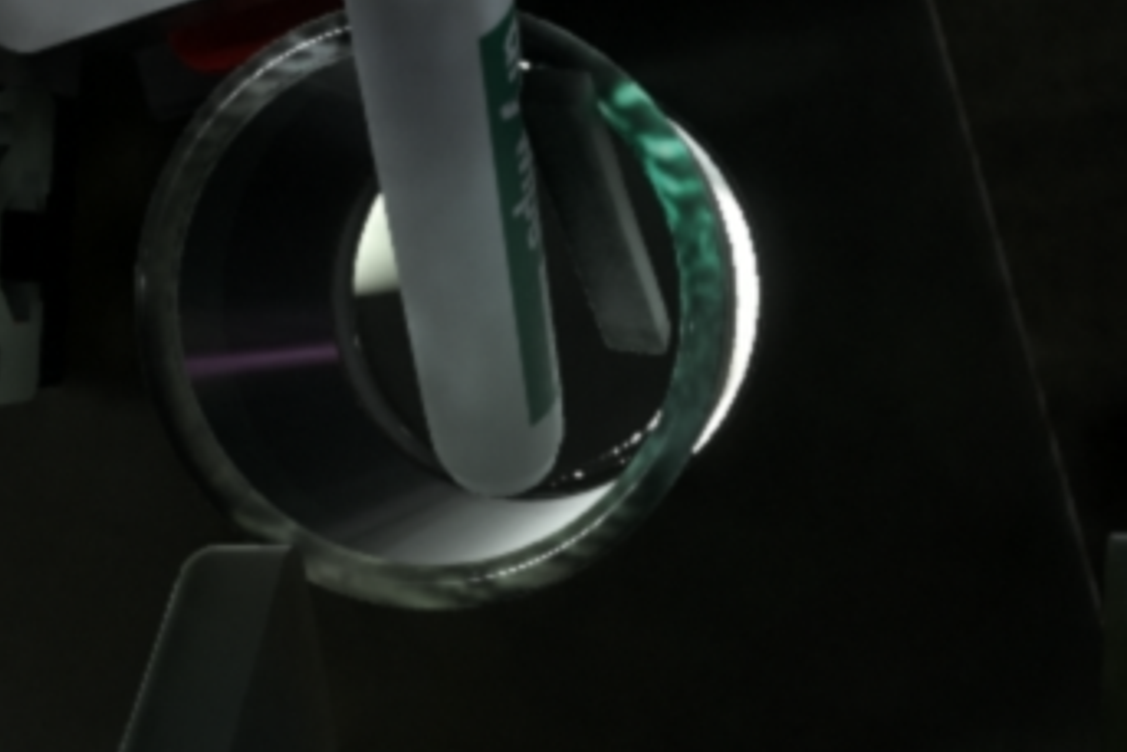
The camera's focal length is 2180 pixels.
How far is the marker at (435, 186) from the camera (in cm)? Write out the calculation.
Physical size ≈ 1.6 cm
Edges: (381, 193), (535, 175)
Size in the image = √((535 - 381)² + (193 - 175)²) = 155 px
Distance from the camera = focal length · physical size / size in the image = 2180 · 1.6 / 155 = 22.5 cm
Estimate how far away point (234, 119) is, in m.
0.230
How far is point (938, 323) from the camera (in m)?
0.274
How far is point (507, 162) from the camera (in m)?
0.222
